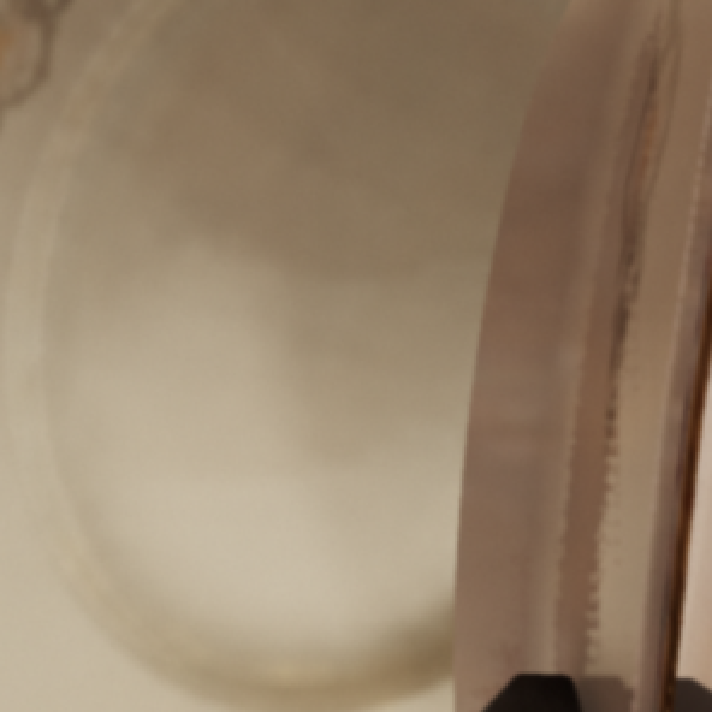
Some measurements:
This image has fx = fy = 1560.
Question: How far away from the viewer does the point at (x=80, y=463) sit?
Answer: About 20.4 cm.

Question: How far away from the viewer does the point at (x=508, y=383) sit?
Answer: About 12.3 cm.

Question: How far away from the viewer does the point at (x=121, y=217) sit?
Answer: About 20.1 cm.

